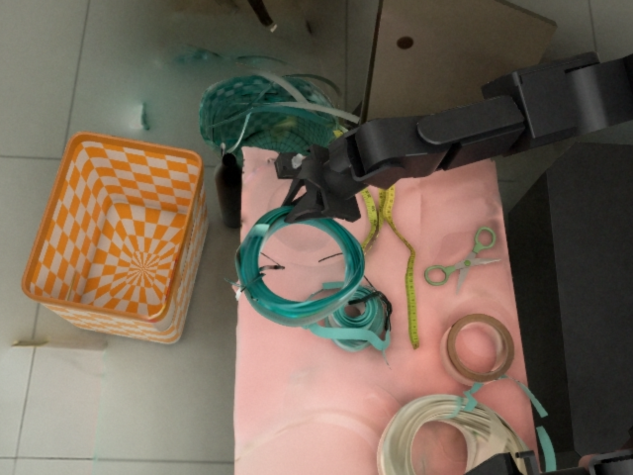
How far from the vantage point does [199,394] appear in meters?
1.302

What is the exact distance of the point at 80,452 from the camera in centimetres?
125.2

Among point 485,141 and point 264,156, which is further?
point 264,156

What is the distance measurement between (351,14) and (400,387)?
963 millimetres

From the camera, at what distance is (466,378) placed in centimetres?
100.5

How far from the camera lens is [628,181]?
1.235 metres

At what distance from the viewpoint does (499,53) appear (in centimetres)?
127.2

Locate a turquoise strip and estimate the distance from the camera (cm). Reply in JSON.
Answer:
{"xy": [344, 332], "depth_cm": 98.2}

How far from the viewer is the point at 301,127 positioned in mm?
1473

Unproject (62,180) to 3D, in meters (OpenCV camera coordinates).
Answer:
(-0.430, -0.097, 1.165)

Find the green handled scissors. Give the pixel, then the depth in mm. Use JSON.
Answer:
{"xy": [462, 276], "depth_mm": 1096}

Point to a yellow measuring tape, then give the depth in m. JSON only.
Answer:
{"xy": [389, 202], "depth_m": 1.122}

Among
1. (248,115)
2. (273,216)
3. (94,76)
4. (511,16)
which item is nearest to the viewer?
(273,216)

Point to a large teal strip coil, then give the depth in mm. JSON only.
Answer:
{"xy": [289, 318], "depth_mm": 884}

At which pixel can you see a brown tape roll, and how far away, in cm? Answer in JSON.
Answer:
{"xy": [500, 343], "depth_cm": 103.8}

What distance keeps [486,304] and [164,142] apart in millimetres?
779

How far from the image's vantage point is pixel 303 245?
3.610 feet

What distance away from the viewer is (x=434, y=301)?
3.554 ft

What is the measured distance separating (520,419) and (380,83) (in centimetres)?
66.3

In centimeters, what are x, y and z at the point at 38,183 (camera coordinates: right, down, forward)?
(-57.9, -11.2, 142.7)

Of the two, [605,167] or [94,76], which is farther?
[94,76]

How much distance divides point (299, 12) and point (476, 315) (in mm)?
921
